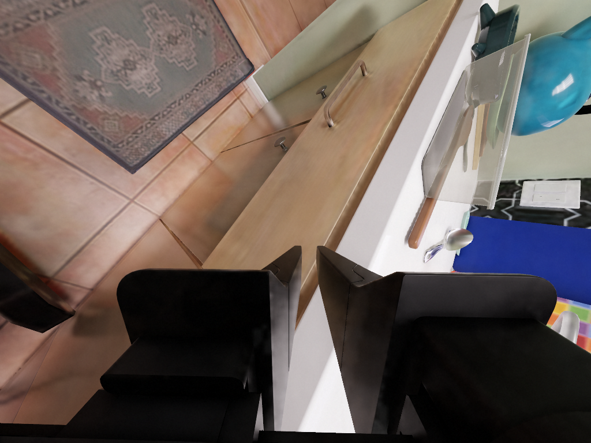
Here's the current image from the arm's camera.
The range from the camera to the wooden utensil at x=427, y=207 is 7.8 inches.
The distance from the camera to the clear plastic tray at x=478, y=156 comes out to 5.9 inches.
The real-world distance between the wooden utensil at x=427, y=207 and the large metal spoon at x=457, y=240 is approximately 11.2 inches.
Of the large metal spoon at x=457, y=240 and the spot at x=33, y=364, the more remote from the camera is the spot at x=33, y=364.
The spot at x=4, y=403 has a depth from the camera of 18.0 inches.
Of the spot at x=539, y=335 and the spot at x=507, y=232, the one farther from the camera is the spot at x=507, y=232.
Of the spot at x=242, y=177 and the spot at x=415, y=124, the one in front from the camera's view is the spot at x=415, y=124.
